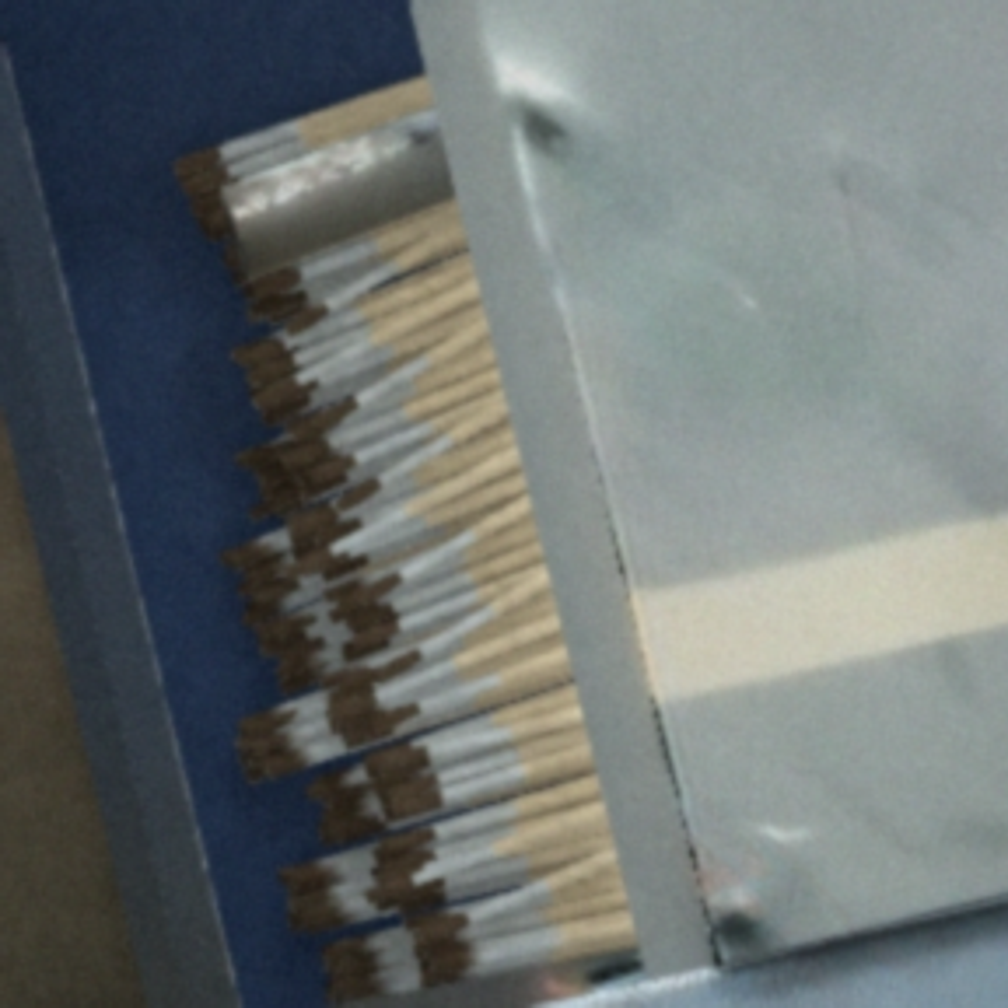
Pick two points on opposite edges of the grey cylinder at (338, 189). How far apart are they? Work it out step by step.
Physical span ≈ 3.1 cm
Endpoints: (322, 147), (357, 237)
Span in pixels = √((357 − 322)² + (237 − 147)²) = 97 px
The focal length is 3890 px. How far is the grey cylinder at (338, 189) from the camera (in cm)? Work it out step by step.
Distance from the camera = focal length × physical span / span in pixels = 3890 × 3.1 / 97 = 124.3 cm
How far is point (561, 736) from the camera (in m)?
1.242
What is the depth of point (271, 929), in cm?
126.0
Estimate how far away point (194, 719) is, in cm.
126.7
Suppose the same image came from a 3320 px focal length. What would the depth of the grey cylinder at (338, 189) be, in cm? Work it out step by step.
Distance from the camera = focal length × physical span / span in pixels = 3320 × 3.1 / 97 = 106.1 cm
